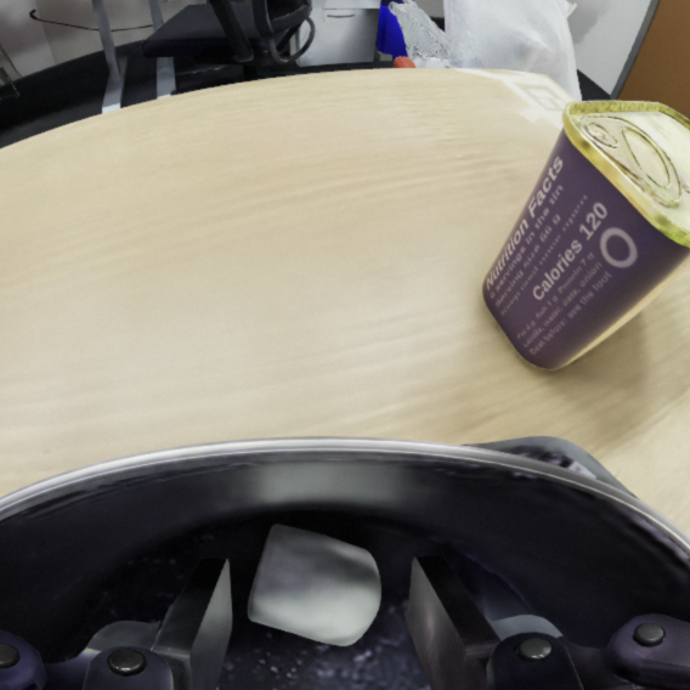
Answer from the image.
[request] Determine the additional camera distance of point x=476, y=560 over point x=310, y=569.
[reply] about 22 mm
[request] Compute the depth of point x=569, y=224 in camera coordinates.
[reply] about 102 mm
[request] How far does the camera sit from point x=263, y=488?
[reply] about 69 mm
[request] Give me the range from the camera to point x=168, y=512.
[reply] about 72 mm
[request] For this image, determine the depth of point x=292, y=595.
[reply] about 82 mm
